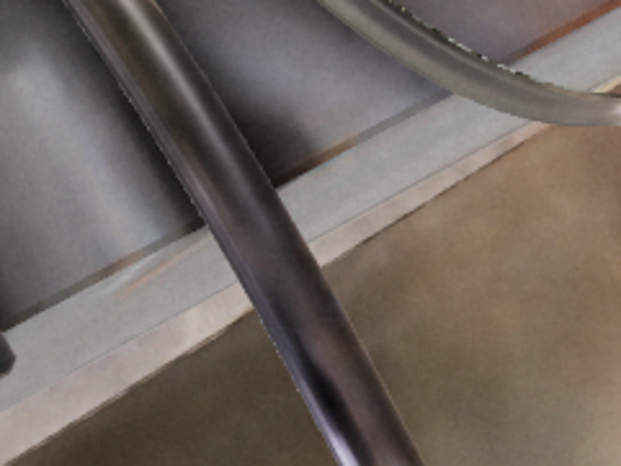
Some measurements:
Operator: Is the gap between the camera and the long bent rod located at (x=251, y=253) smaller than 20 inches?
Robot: yes
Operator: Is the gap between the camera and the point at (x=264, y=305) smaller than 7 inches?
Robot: no
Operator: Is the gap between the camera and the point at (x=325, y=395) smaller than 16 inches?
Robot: yes
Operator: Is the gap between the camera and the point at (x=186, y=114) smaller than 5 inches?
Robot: no
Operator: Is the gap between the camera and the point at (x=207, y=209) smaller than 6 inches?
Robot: no
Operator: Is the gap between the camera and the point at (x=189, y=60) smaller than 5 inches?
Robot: no
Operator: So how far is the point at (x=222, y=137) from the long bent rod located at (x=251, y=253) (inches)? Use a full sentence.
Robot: The estimated distance from the long bent rod located at (x=251, y=253) to the point at (x=222, y=137) is 1 inch.
